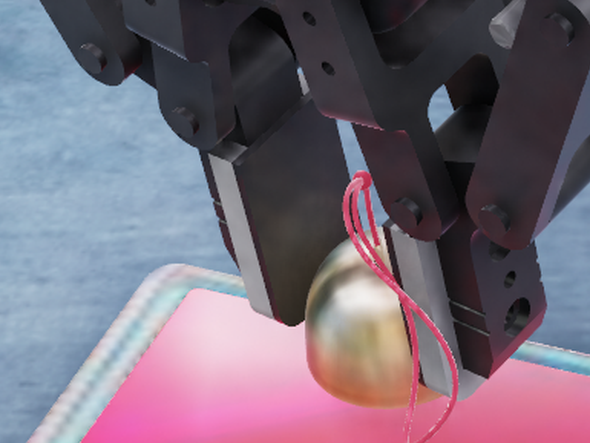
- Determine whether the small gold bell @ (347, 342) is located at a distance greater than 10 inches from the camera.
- yes
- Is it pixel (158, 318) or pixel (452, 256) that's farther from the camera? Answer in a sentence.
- Pixel (158, 318) is deeper.
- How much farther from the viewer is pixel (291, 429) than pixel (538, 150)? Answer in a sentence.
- I'd say 4.4 inches.
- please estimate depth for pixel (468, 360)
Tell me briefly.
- Close to 24.2 inches.
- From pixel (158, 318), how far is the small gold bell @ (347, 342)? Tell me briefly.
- Around 3.1 inches, point to point.
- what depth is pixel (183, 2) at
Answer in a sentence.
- The camera is 23.0 inches from pixel (183, 2).
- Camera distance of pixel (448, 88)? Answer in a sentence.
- The camera is 23.5 inches from pixel (448, 88).
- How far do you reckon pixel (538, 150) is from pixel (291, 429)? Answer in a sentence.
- I'd say 5.0 inches.
